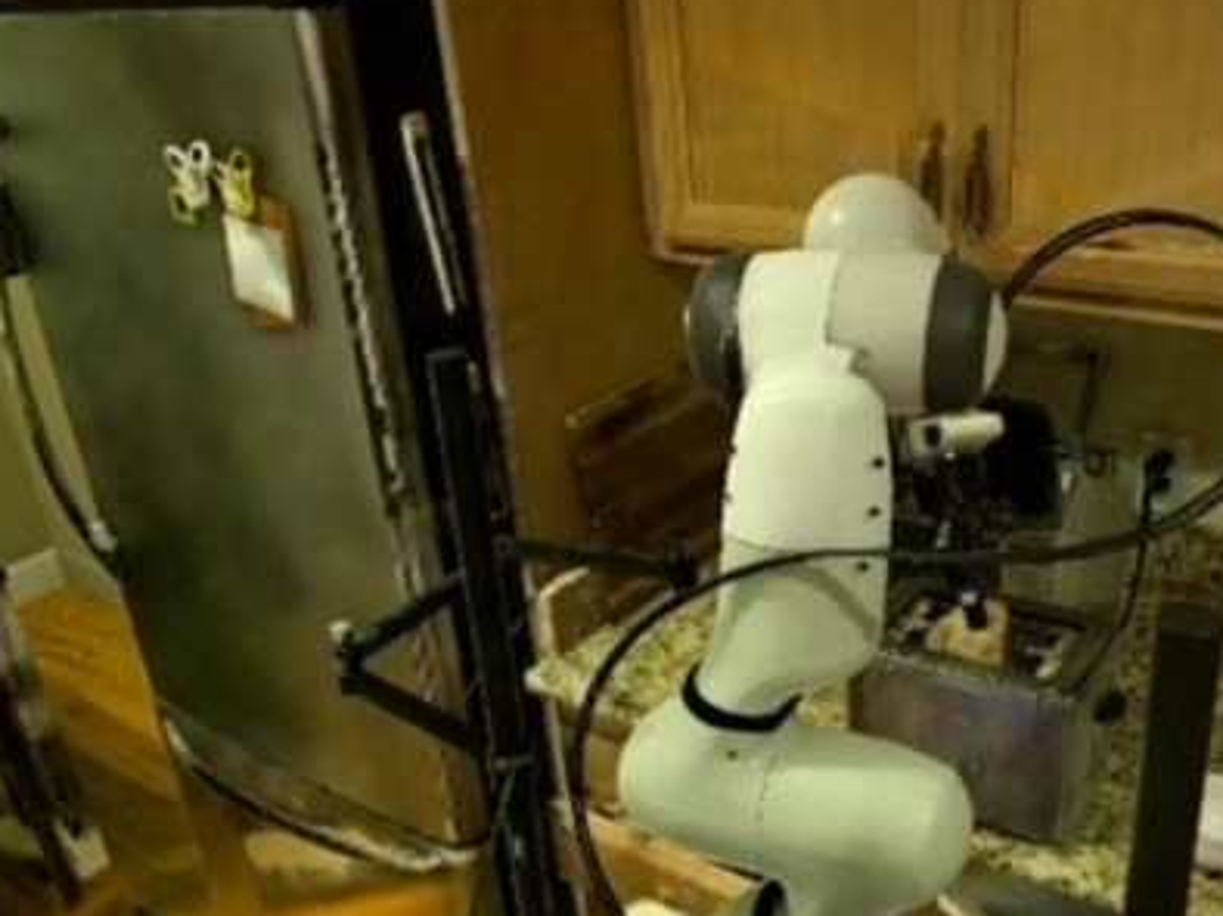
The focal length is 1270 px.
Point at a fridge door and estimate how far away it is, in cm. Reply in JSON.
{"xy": [225, 439], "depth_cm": 162.8}
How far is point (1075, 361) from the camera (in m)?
1.721
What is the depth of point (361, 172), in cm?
133.0
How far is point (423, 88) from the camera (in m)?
1.368
